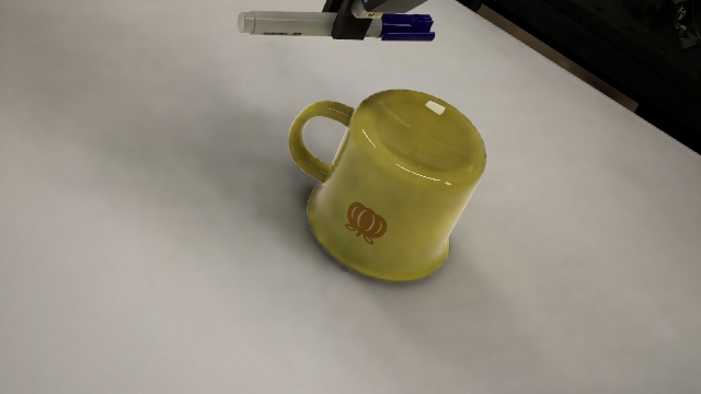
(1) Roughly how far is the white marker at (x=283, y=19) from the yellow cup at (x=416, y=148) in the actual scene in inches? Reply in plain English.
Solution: I'd say 4.5 in.
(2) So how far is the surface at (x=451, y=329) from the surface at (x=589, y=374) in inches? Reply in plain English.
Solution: About 3.7 in, straight-line.
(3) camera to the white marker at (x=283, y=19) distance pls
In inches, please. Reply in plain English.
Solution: Roughly 37.4 in.
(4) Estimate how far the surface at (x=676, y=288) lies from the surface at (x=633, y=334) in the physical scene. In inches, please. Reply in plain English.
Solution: That's roughly 2.6 in.
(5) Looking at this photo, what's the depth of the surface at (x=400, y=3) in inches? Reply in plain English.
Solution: 35.7 in, roughly.
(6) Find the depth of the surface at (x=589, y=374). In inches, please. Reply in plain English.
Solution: It's 38.8 in away.
